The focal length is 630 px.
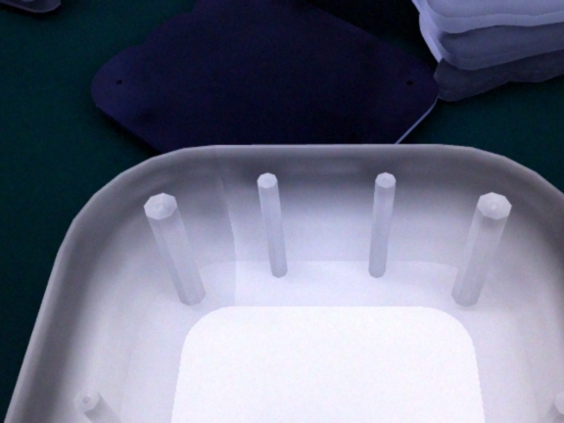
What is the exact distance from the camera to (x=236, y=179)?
126 millimetres

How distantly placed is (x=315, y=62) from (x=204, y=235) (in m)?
0.098

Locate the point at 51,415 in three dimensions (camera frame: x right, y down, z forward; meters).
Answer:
(-0.036, 0.032, 0.102)

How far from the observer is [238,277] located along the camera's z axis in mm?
144

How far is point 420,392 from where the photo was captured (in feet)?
0.418

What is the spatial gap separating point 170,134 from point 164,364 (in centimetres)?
8.7

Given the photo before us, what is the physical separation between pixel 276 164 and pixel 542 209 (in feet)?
0.164

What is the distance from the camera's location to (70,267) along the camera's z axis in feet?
0.359

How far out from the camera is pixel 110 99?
0.691ft

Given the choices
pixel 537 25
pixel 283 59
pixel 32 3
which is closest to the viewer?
pixel 537 25

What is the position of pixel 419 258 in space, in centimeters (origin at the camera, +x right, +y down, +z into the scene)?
(3.1, 1.1, 14.1)

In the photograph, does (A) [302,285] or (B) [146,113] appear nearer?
(A) [302,285]

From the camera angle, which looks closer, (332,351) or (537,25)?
(332,351)

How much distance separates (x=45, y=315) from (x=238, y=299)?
50mm

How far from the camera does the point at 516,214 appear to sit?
12.0 centimetres

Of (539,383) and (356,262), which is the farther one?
(356,262)

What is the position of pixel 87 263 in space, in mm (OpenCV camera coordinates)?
(-35, 9, 116)

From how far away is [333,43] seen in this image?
22.0 cm

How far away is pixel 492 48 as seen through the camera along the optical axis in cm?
19.4

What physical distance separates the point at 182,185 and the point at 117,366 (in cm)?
3.8

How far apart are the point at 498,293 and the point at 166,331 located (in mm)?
72

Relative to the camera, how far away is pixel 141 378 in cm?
13.0

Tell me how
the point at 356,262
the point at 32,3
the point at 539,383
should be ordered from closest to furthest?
1. the point at 539,383
2. the point at 356,262
3. the point at 32,3
